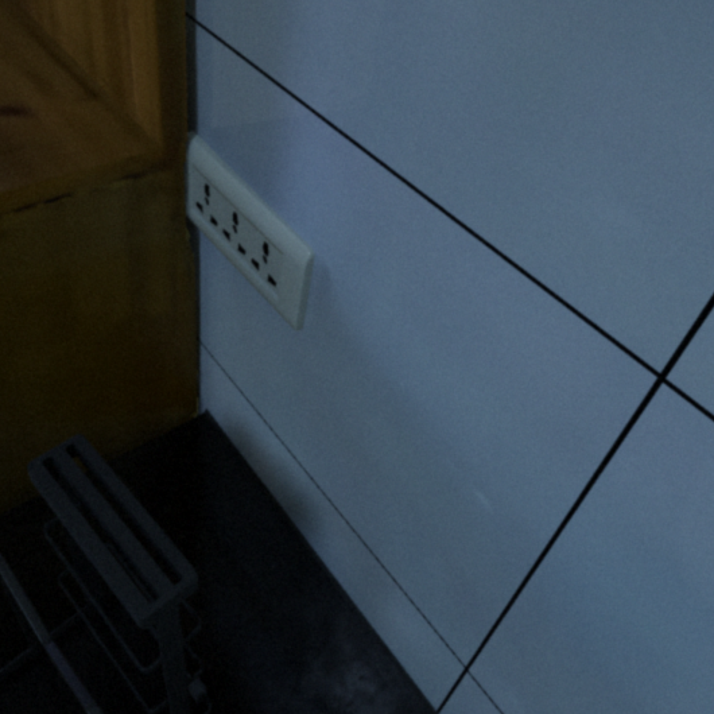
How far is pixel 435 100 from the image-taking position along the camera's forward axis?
0.991 feet

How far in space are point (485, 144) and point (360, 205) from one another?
0.100 meters

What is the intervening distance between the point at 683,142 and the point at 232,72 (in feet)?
0.944

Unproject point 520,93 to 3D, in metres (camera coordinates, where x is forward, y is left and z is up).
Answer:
(0.267, -0.063, 0.104)

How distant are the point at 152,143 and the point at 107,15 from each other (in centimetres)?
9.0

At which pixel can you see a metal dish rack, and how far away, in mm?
(51, 465), 415 mm

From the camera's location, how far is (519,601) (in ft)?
1.357

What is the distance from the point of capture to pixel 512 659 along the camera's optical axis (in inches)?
17.52

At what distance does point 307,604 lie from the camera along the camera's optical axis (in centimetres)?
60.4

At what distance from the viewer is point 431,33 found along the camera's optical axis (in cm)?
28.7

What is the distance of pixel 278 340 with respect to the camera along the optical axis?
52.1 cm

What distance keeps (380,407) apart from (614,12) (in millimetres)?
272

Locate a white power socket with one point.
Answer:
(284, 262)

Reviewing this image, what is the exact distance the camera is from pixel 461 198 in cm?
31.5

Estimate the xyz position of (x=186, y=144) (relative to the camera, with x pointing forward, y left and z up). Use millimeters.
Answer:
(490, 122, 154)

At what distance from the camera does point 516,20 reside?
254mm
